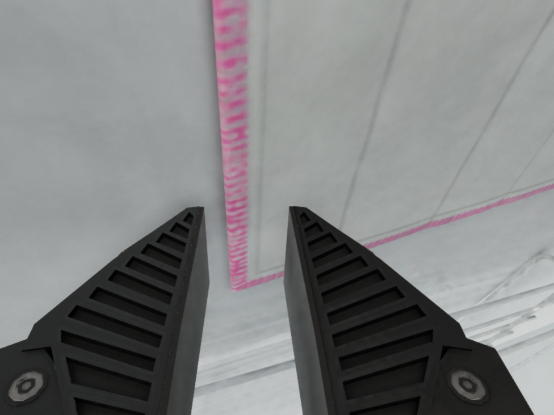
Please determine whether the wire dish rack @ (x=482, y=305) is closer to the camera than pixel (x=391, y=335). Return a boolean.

False

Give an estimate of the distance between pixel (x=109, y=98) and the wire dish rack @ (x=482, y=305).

25.0 cm or so.

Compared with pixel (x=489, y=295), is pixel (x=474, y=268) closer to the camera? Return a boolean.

True

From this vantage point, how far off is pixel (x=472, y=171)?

About 15.4 cm.

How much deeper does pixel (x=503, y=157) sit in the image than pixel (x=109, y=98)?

Estimated 8.1 cm.

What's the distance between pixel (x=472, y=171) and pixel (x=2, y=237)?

Looks like 16.2 cm.

